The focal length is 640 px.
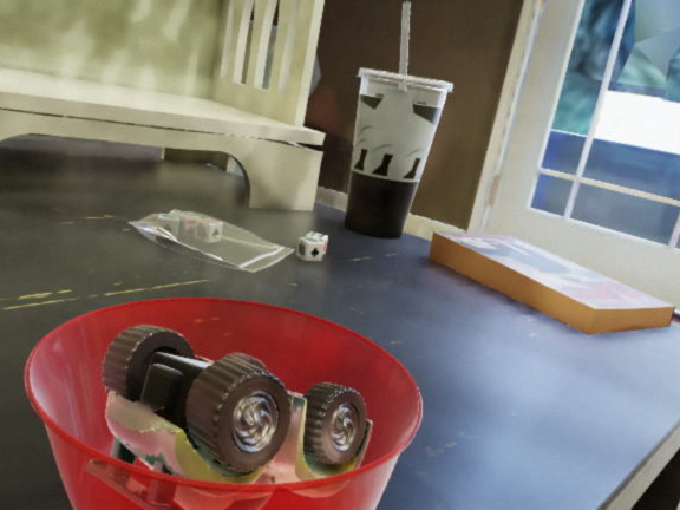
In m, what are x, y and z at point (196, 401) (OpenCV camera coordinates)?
(-0.037, 0.038, 0.165)

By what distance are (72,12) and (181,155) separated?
0.710 feet

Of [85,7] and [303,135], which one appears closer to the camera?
[303,135]

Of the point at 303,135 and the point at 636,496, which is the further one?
the point at 303,135

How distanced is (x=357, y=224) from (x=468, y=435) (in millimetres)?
368

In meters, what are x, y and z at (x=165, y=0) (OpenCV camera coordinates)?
(-0.217, -0.317, 0.792)

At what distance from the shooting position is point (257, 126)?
0.64 m

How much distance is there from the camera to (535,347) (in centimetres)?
41.3

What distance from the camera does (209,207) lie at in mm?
632

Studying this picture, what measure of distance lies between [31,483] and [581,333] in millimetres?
374

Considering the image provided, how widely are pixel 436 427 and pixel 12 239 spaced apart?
1.029 ft

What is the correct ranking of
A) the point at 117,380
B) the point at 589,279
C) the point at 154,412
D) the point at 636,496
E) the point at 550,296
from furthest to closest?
the point at 589,279 → the point at 550,296 → the point at 636,496 → the point at 117,380 → the point at 154,412

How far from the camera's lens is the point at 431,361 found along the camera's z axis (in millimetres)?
359

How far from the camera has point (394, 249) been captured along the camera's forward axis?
0.60 meters

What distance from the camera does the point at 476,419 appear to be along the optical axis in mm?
303

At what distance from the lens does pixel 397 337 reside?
0.39 m

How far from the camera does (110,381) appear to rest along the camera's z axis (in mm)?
200
